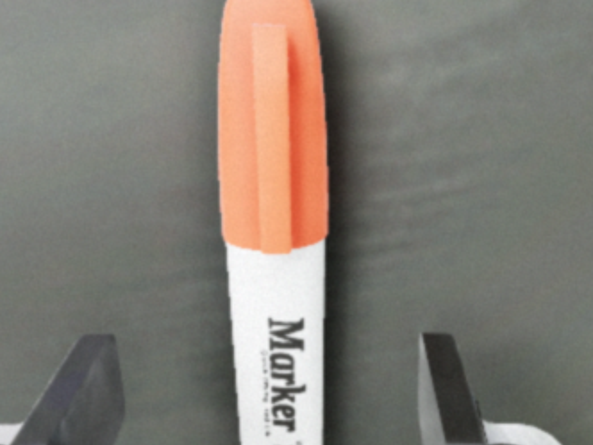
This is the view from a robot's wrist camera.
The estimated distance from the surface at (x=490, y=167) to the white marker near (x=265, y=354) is 66 mm.
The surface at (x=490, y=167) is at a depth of 152 mm.
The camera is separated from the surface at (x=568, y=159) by 151 mm.
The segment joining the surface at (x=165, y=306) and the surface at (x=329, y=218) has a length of 46 mm.
